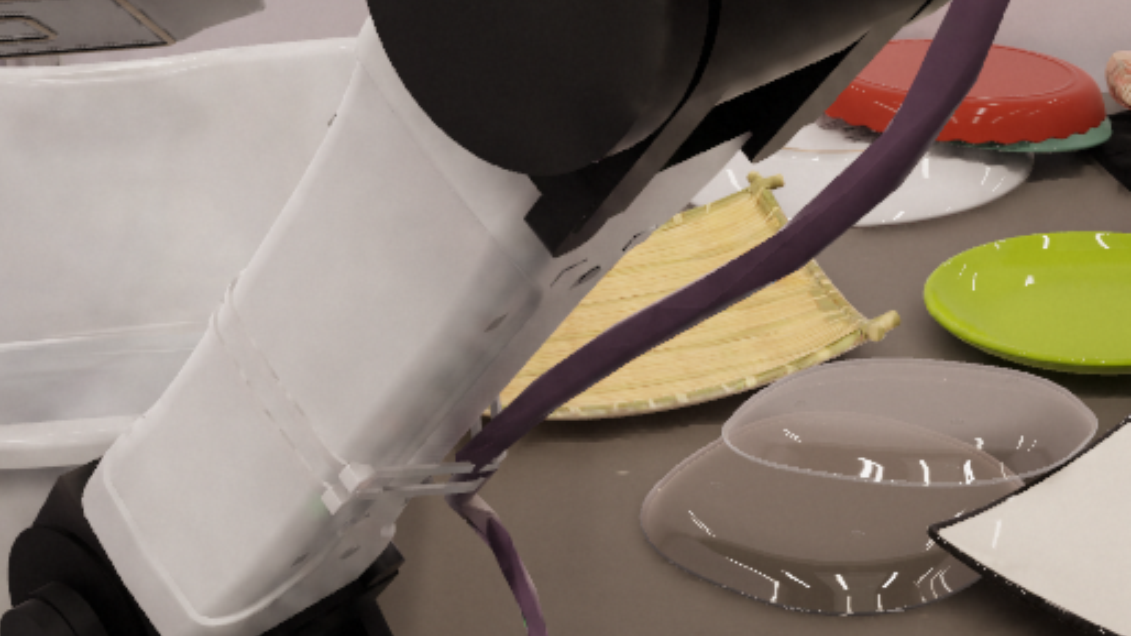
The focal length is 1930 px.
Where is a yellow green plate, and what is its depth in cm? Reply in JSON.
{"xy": [1019, 300], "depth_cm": 92.5}
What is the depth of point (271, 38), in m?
1.261
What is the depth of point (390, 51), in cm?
30.9
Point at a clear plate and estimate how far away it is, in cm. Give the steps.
Pixel: (962, 430)
Endpoints: (724, 422), (1097, 422)
Span in the image = 1097 − 724 = 373 px
Physical span ≈ 14.8 cm
Depth = focal length × physical span ÷ span in the image = 1930 × 14.8 ÷ 373 = 76.6 cm
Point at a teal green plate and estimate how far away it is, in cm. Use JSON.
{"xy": [1044, 146], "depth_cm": 106.9}
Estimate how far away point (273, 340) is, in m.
0.398
